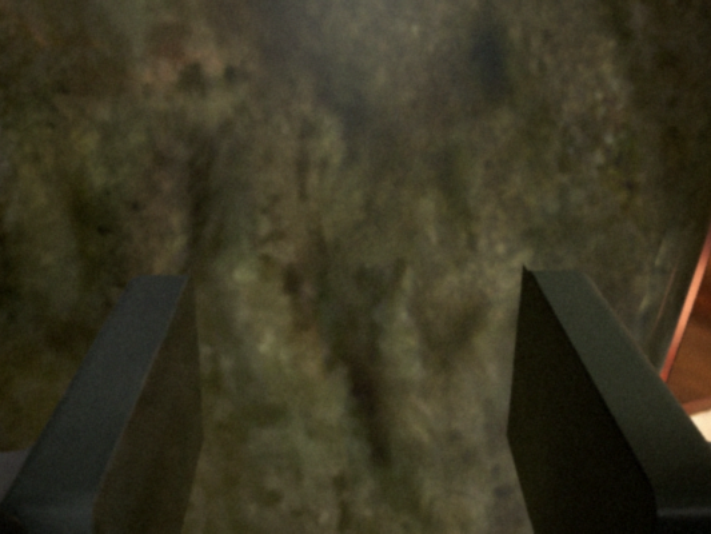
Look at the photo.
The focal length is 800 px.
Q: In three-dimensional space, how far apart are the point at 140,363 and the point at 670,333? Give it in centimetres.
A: 24.0 cm
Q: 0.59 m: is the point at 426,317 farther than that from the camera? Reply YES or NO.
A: NO
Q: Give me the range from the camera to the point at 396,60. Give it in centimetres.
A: 26.9 cm
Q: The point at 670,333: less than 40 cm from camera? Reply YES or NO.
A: YES
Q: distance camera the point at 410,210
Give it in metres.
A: 0.264 m
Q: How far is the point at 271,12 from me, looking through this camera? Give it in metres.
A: 0.269 m
